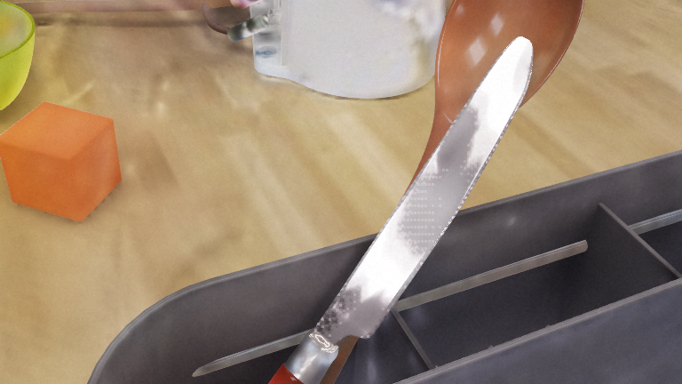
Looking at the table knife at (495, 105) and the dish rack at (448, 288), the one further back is the dish rack.
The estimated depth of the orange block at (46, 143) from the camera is 0.435 m.
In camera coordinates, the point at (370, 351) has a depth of 0.249 m.
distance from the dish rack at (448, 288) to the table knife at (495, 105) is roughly 0.078 m
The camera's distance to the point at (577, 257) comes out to 0.293 m.
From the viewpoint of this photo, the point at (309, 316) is 0.238 m away.
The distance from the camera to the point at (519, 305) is 0.294 m.
